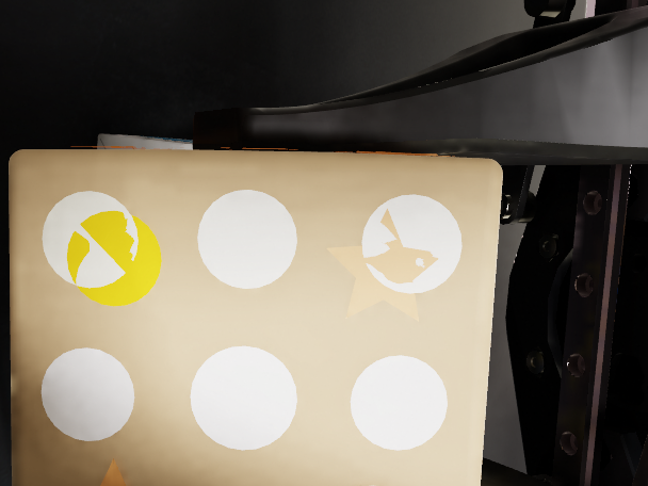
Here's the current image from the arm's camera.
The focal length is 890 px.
Along the viewing direction, how far away is the puzzle cube at (x=197, y=335)?
[A] 16 mm
[B] 100 mm
[C] 29 mm
[D] 54 mm
B
From the camera's point of view, how much farther is point (x=626, y=204) than point (x=177, y=435)?
[A] 44 mm
[B] 93 mm
[C] 64 mm
C
Range to point (x=643, y=246)?
[A] 172 mm
[B] 288 mm
[C] 103 mm
A
